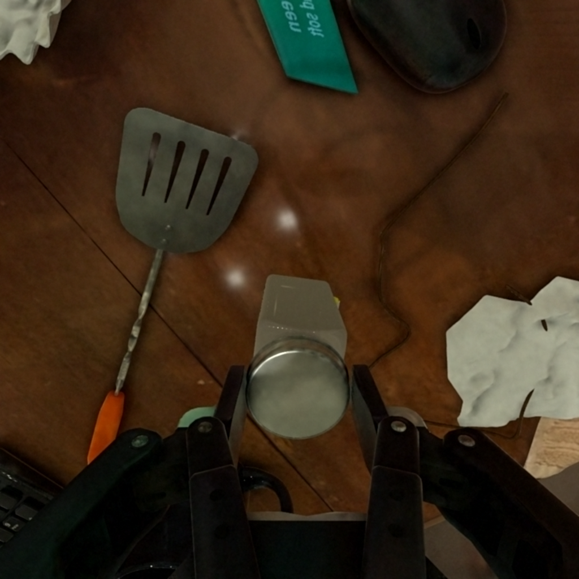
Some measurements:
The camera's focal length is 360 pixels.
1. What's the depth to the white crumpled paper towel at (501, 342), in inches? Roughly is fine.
10 in
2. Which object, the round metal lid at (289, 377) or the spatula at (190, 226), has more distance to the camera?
The spatula
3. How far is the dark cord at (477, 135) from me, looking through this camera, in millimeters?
217 mm
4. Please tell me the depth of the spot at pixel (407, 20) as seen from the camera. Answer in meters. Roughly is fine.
0.18 m
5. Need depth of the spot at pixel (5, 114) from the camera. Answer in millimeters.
218 mm
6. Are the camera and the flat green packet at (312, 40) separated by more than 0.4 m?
No
